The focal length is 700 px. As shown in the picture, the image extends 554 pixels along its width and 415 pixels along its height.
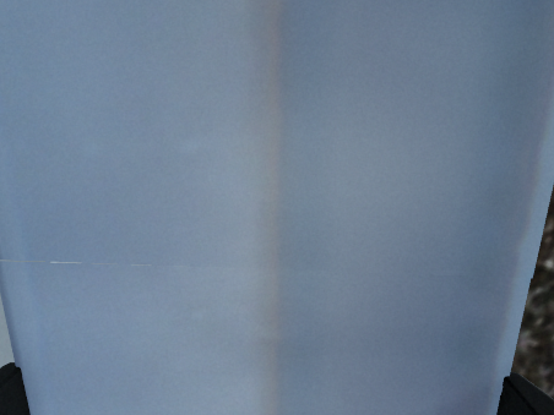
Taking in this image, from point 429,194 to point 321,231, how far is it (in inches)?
0.60

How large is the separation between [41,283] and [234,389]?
3.3cm

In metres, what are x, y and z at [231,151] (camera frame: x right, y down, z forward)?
(-0.006, -0.007, 0.090)

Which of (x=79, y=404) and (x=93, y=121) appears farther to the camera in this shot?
(x=79, y=404)

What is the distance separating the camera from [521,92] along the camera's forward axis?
3.34 inches

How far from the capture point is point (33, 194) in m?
0.094

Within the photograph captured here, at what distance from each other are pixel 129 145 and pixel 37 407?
49 millimetres

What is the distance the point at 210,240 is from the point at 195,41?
1.09 inches

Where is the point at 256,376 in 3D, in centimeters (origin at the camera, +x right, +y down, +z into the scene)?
(-0.3, 2.6, 10.8)

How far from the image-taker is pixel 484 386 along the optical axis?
0.108 metres

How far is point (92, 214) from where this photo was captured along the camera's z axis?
0.095 metres

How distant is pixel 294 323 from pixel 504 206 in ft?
0.112

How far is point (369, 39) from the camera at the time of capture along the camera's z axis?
0.082 meters

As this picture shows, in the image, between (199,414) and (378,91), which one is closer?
(378,91)

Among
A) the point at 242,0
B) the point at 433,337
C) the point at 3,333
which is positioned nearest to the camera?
the point at 242,0

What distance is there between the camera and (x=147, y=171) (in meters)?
0.092

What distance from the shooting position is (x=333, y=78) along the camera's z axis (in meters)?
0.085

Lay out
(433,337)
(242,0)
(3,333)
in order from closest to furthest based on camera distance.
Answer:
1. (242,0)
2. (433,337)
3. (3,333)

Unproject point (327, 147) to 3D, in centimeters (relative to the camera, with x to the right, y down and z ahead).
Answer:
(0.6, -0.8, 8.9)

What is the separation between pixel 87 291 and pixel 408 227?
0.046 m

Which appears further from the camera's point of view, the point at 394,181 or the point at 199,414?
the point at 199,414

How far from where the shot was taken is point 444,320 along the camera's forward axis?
4.02 inches

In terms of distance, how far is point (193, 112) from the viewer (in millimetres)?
88
